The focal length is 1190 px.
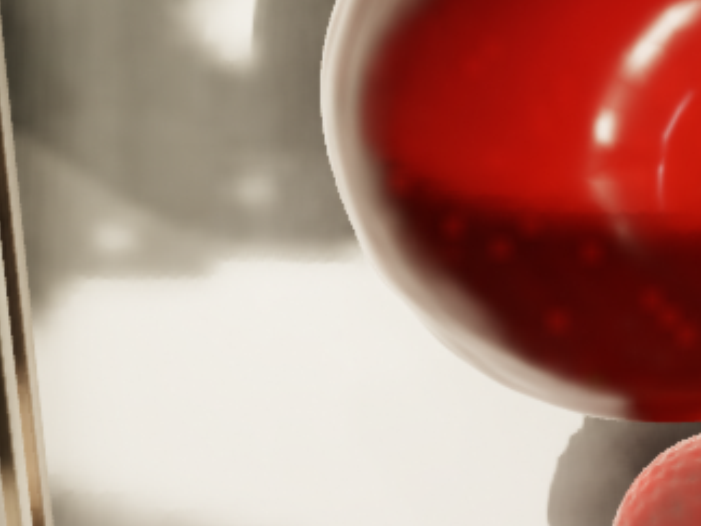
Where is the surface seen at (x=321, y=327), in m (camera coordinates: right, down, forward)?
(-0.005, 0.010, 0.191)

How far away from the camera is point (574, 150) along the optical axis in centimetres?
11.5

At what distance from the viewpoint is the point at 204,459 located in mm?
196

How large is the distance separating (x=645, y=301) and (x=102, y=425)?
0.101 m

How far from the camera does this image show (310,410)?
0.196 m

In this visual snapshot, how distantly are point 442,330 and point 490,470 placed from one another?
0.223ft

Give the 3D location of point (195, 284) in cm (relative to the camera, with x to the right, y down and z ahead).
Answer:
(-2.4, 0.3, 18.6)

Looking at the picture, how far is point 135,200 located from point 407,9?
0.068 metres

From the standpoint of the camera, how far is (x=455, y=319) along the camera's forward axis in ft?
0.443

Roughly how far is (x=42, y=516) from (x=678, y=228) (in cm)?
11.0

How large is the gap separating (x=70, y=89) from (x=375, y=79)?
0.204ft

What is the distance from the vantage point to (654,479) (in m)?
0.188

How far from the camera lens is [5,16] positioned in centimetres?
17.0

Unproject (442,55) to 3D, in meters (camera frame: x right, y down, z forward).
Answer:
(0.009, -0.020, 0.122)

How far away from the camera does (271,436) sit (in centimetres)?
19.6

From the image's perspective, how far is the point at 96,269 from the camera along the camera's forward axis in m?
0.183

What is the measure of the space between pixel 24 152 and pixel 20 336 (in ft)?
0.092

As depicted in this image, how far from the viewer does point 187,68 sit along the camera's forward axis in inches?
6.93
